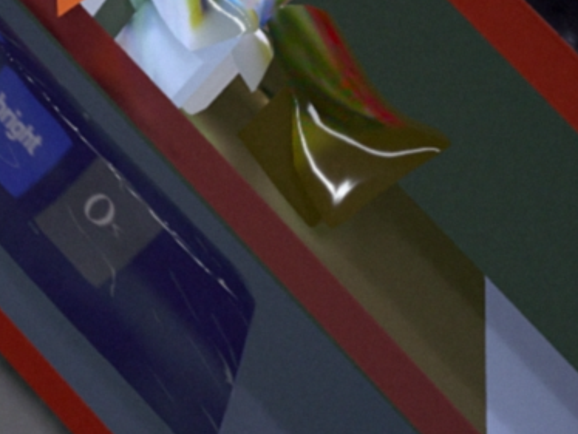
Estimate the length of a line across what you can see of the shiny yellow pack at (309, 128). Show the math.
Real size ≈ 20.2 cm
Opposite edges: (264, 172), (367, 74)
Size in pixels = √((367 - 264)² + (172 - 74)²) = 142 px
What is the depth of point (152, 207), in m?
0.845
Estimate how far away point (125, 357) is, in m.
0.819
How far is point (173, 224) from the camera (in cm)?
85.1
